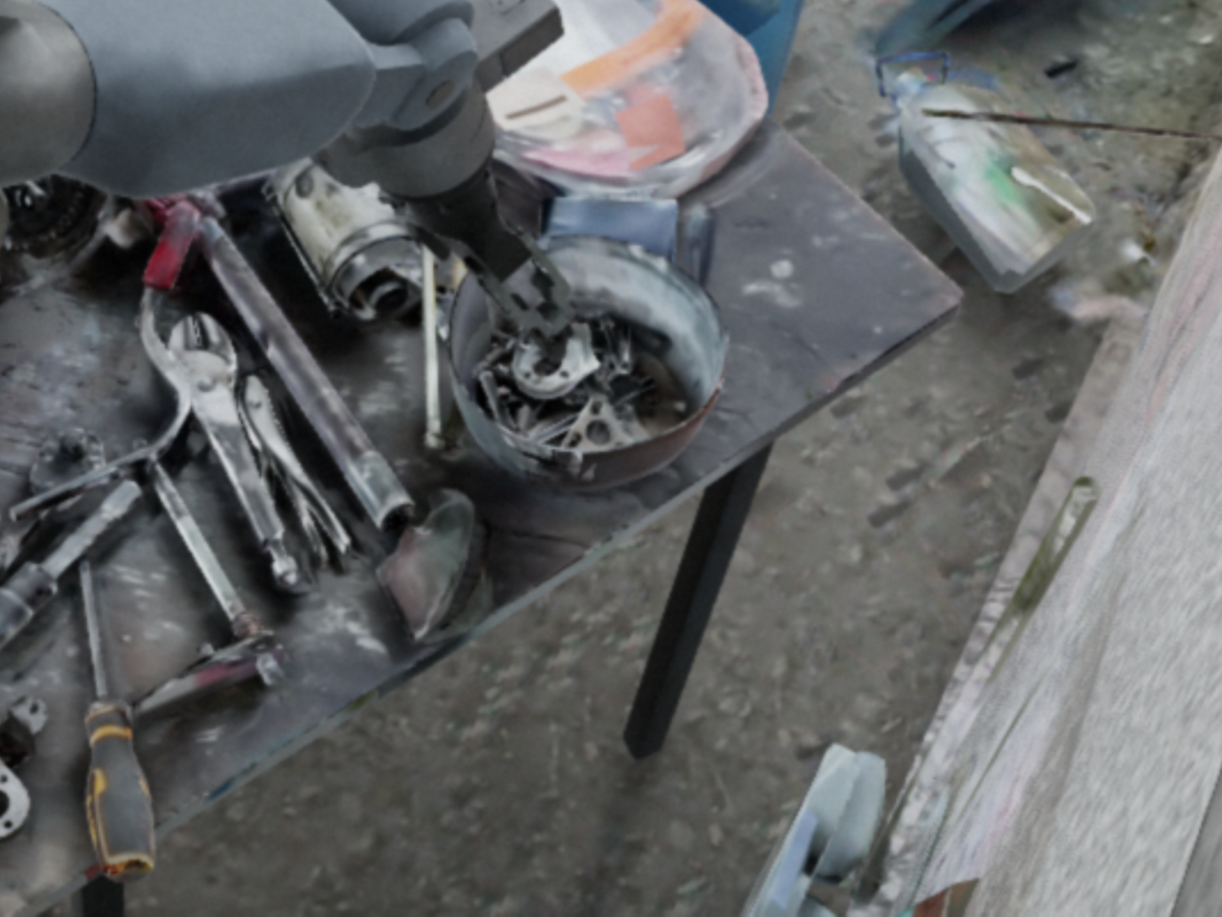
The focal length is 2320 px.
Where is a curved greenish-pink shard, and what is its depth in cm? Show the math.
Pixel: (441, 558)
Opposite edges: (396, 612), (472, 503)
Size in the image = √((472 - 396)² + (612 - 503)²) = 133 px
Actual size ≈ 8.5 cm
Depth = focal length × actual size / size in the image = 2320 × 8.5 / 133 = 148.3 cm
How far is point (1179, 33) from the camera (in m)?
3.057
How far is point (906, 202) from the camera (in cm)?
276.8
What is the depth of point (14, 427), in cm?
149.1
